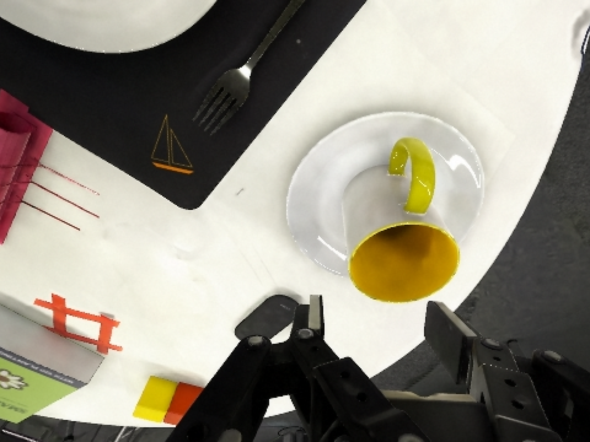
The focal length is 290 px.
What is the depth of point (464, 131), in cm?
26.1
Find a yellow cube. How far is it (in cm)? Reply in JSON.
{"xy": [146, 408], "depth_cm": 48.1}
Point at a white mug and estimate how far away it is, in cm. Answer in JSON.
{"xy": [398, 228], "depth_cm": 30.6}
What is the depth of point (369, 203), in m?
0.231
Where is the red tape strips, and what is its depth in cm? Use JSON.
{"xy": [55, 305], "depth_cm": 41.7}
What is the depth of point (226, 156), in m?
0.279
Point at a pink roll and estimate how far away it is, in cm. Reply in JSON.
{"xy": [6, 143], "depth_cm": 25.3}
